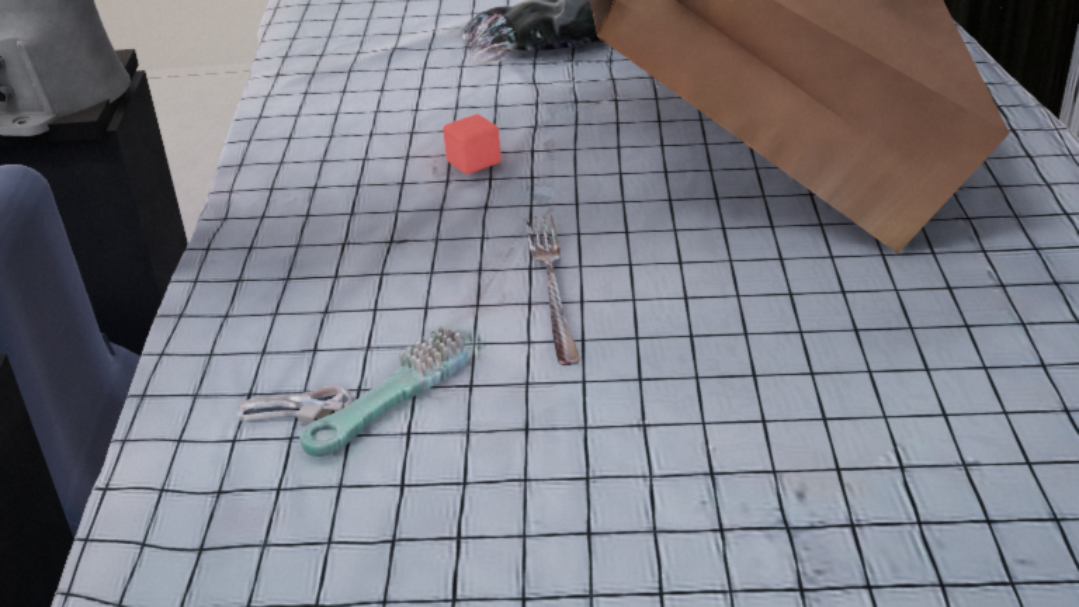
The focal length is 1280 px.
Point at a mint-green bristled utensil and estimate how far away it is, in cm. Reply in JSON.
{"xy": [388, 392], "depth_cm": 85.5}
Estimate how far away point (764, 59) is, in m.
0.920
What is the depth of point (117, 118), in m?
1.256
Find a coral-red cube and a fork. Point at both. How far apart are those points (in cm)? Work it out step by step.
Coral-red cube: pixel (476, 142), depth ≈ 110.5 cm
Fork: pixel (561, 333), depth ≈ 90.9 cm
Offset across the image ≈ 17.5 cm
Depth offset = 110.5 - 90.9 = 19.6 cm
Total distance = √(offset across the image² + depth offset²) = √(17.5² + 19.6²) = 26.3 cm
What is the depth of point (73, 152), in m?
1.245
